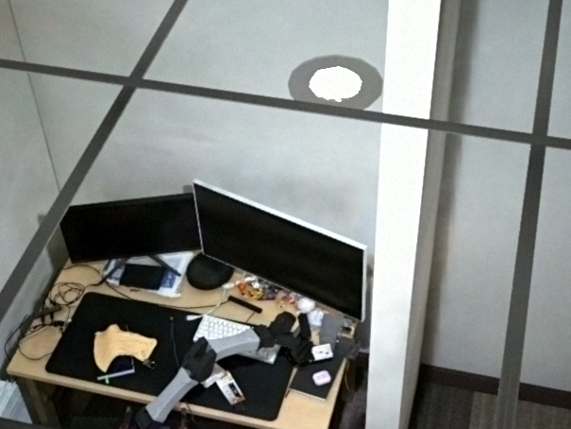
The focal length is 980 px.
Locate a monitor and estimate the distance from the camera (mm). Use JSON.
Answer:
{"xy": [279, 263], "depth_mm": 3671}

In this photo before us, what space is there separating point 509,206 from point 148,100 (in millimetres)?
1402

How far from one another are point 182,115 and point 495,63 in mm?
1196

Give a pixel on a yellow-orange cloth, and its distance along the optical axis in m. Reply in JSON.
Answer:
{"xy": [124, 345], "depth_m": 3.646}

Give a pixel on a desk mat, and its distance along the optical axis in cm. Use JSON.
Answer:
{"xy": [94, 316], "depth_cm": 383.0}

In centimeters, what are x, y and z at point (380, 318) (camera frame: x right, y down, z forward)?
(30.7, 33.6, 316.7)

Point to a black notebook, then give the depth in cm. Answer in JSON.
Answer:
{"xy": [302, 386], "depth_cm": 355.8}

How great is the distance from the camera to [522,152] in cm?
344.0

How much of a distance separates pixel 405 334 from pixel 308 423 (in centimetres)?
54.3

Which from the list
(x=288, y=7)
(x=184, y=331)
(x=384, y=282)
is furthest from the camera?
(x=184, y=331)

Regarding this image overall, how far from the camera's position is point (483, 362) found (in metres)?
4.309

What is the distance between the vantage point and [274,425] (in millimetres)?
3463

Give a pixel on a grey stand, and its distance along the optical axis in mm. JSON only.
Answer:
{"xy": [327, 324], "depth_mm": 3664}

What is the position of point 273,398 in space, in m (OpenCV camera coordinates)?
(-0.044, 0.661, 3.540)

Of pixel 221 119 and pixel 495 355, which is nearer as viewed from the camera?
pixel 221 119

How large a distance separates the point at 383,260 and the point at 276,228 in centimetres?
66.5

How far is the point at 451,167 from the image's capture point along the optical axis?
11.717ft

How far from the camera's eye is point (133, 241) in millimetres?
3830

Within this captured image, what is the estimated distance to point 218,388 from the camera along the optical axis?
357.5cm

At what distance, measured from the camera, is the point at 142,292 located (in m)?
3.914

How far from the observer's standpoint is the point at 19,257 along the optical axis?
12.935ft

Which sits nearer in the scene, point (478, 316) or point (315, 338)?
point (315, 338)
